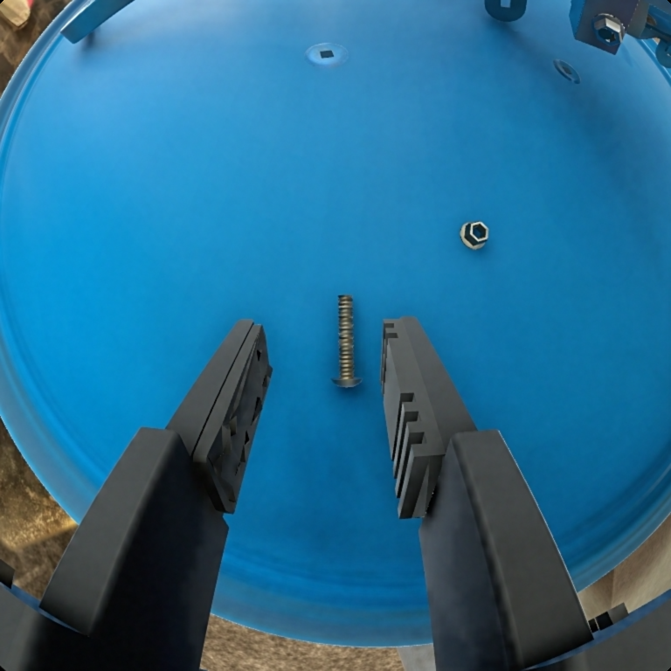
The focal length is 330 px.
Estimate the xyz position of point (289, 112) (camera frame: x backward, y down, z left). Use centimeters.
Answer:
(-10.3, -8.5, 1.7)

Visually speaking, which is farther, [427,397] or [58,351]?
[58,351]

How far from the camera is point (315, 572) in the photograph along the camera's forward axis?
0.116 metres

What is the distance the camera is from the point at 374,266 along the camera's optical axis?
10.3 centimetres

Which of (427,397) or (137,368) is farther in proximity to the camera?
(137,368)

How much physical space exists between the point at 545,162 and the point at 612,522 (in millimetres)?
186

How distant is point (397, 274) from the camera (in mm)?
103

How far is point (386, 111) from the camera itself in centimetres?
10.2

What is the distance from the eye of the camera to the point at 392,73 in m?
0.102

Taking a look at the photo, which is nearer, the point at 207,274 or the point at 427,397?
the point at 427,397

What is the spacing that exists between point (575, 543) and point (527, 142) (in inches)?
7.61

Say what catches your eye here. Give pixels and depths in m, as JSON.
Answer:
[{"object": "small metal nut", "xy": [467, 231], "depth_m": 0.098}, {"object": "brass bolt", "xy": [345, 379], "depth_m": 0.097}]

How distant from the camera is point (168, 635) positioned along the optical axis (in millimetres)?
21

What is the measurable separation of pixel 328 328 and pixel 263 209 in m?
0.047

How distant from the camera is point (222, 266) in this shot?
0.343 ft

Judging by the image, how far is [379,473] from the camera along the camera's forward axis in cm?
10.8

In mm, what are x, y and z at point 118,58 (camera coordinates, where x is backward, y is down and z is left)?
(-109, -161, 127)

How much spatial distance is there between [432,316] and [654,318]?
126 mm
